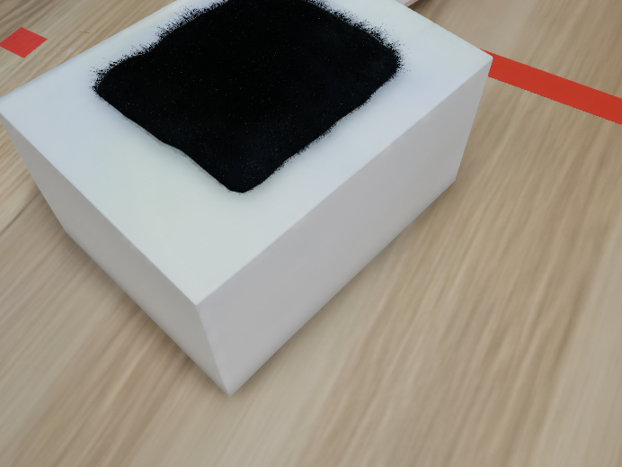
<question>what depth is the point at (236, 33) at
(Unit: centimetres)</question>
<answer>Approximately 25.7 cm.</answer>
<question>Please estimate how far the point at (13, 450) lies from the point at (441, 130). (Unit: centimetres)</question>
<answer>Approximately 20.3 cm.</answer>
<question>what depth is the point at (441, 130) at
(Unit: centimetres)</question>
<answer>Approximately 27.0 cm.</answer>
